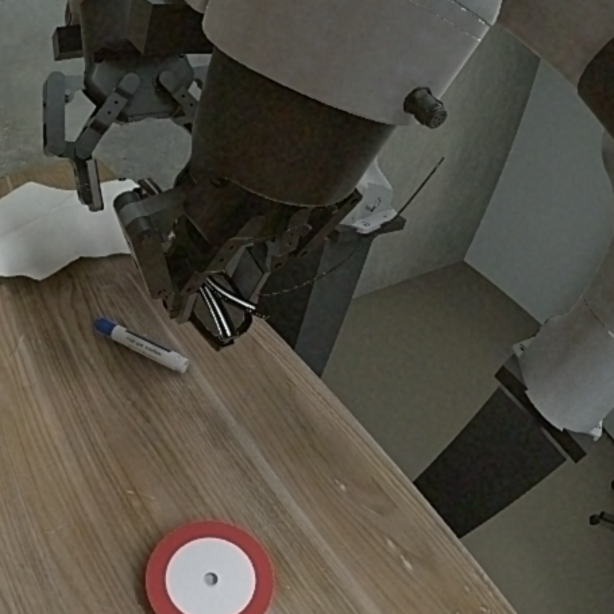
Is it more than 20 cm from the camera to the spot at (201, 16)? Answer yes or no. No.
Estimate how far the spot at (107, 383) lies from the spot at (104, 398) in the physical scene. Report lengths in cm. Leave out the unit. 1.9
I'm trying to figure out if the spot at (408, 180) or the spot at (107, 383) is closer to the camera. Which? spot at (107, 383)
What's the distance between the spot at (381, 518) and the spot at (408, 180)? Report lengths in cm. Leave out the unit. 174.4
